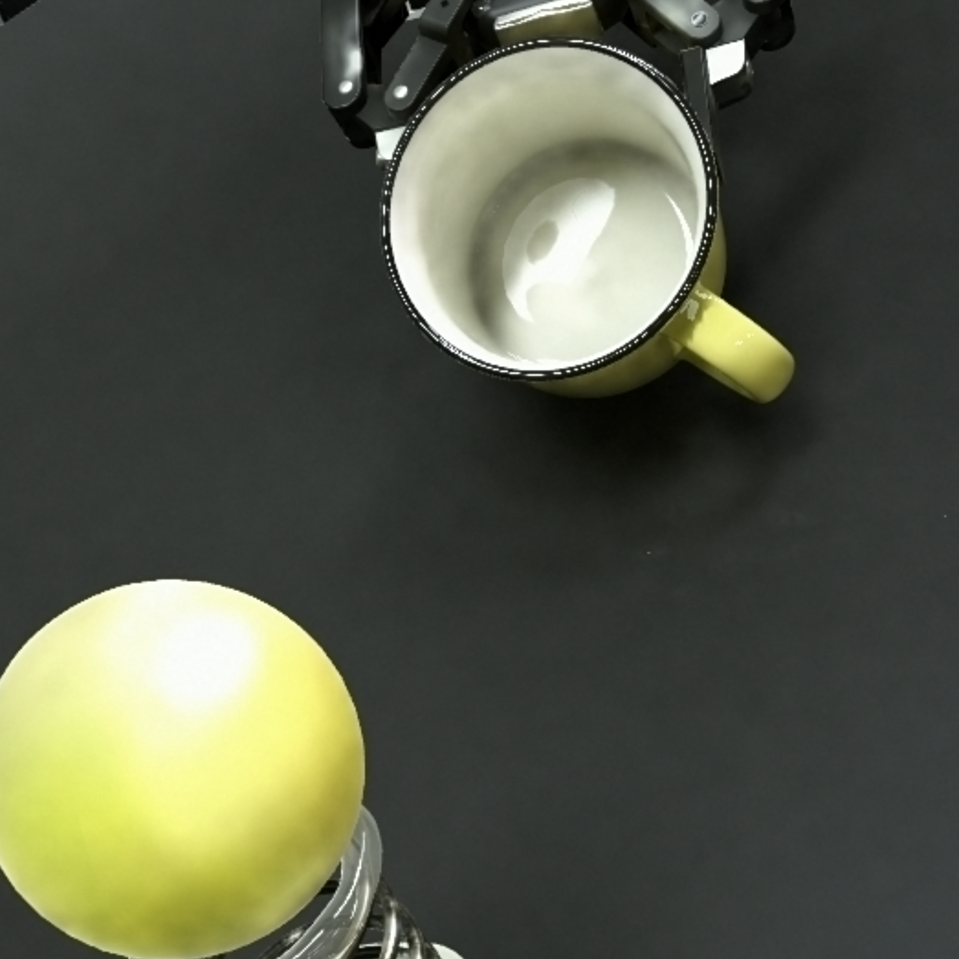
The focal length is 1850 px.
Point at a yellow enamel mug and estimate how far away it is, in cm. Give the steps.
Position in the image: (582, 173)
Endpoints: (487, 52), (620, 393)
Span in the image = sqrt((620 - 487)^2 + (393 - 52)^2) = 366 px
Physical span: about 10.9 cm
Depth = focal length * physical span / span in the image = 1850 * 10.9 / 366 = 55.1 cm
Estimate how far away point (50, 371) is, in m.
0.701
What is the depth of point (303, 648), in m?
0.332
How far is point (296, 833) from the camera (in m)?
0.320
